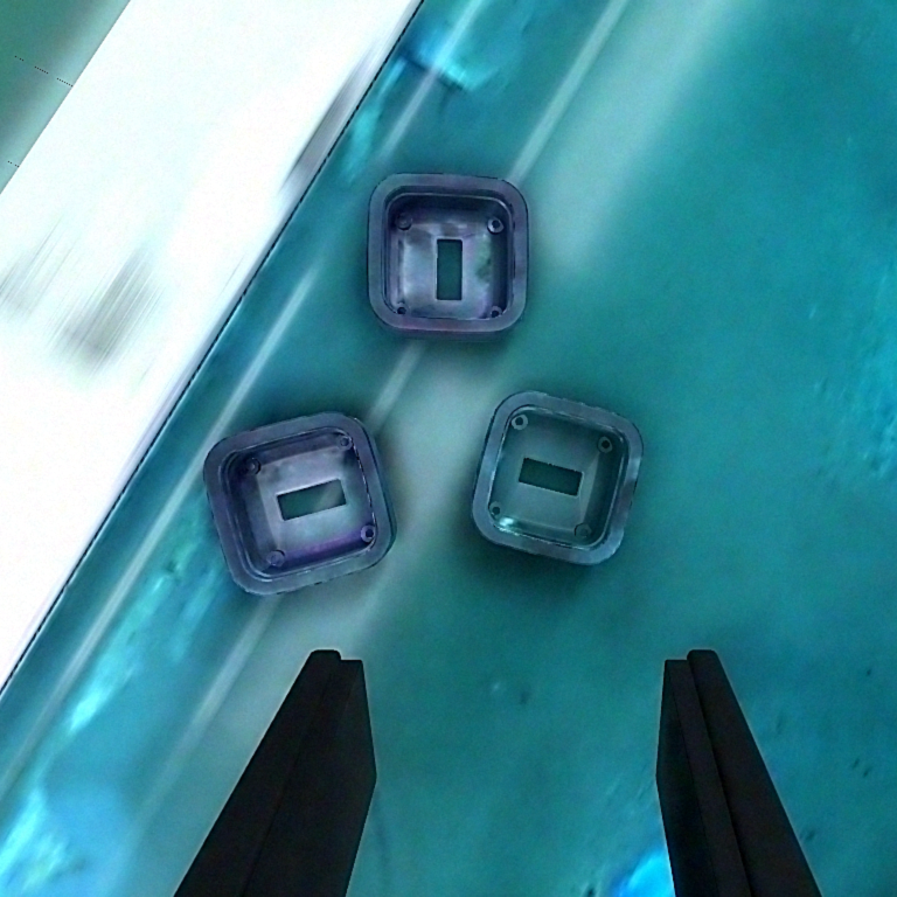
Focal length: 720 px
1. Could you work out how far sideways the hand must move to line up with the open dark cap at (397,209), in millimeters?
26 mm left.
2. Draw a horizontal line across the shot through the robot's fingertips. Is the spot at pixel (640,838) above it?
No.
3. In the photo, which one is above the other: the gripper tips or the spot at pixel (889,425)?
The spot at pixel (889,425).
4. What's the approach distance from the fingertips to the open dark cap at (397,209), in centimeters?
Approximately 8 cm.
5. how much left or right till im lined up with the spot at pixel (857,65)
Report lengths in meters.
0.08 m right.
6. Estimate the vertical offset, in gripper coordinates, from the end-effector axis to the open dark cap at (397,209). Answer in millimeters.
63 mm up.
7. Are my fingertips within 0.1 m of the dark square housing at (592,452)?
Yes.
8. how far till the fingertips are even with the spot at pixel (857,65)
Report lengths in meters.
Approximately 0.11 m.
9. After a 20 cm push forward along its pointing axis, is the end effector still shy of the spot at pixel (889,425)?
No.
